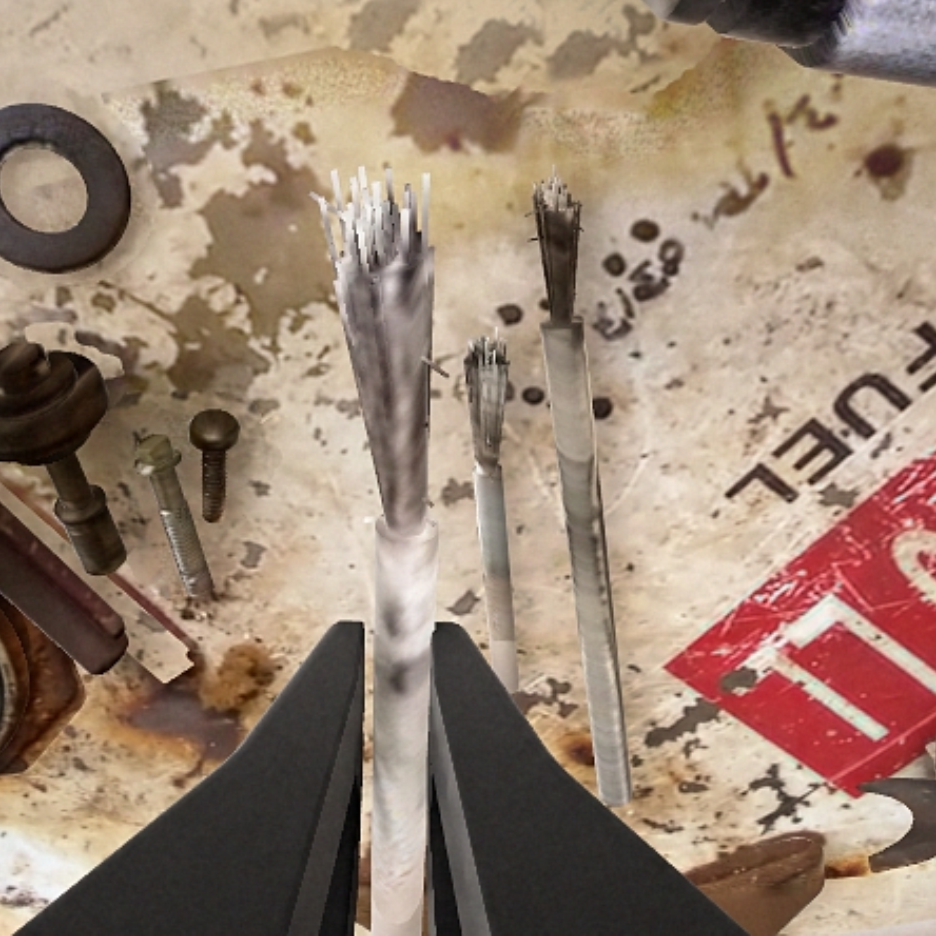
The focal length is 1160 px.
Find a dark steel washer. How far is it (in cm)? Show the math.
Position in the image: (93, 146)
Endpoints: (42, 103), (42, 273)
Apparent span = 273 - 103 = 170 px
Physical span ≈ 2.9 cm
Depth = focal length · physical span / apparent span = 1160 · 2.9 / 170 = 19.8 cm
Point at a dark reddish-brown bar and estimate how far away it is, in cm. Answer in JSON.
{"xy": [53, 603], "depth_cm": 23.0}
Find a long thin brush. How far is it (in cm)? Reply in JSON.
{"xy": [561, 277], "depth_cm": 19.7}
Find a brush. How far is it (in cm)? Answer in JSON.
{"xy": [405, 555], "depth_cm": 10.5}
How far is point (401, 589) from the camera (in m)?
0.107
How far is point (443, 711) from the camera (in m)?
0.092
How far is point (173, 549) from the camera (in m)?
0.228
